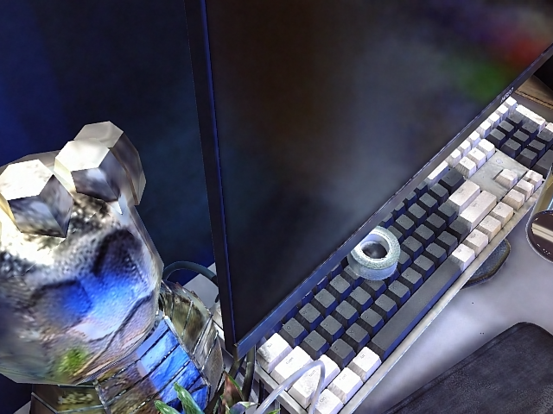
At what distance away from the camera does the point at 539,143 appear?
594 millimetres

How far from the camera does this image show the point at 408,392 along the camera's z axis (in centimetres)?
45.5

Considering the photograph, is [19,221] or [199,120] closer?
[199,120]

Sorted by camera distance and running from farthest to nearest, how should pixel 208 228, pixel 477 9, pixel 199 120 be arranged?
pixel 208 228 > pixel 477 9 > pixel 199 120

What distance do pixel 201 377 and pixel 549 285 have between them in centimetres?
34.6

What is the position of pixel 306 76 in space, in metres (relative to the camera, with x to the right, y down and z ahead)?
(0.011, -0.048, 0.206)

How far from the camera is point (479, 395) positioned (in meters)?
0.424

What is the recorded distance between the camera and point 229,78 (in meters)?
0.173

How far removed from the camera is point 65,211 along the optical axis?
9.14 inches

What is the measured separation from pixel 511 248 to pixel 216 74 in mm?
472

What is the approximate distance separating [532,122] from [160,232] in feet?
1.396

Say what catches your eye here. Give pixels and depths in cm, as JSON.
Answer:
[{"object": "pineapple", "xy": [234, 394], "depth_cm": 23.7}]

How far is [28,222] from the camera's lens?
0.740 feet

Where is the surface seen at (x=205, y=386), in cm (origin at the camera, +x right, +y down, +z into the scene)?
(-4.8, 12.2, 37.9)

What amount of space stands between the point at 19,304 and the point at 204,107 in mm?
119

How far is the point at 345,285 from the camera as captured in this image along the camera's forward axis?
1.545 ft

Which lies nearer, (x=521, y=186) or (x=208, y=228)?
(x=208, y=228)

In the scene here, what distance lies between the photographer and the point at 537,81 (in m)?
0.701
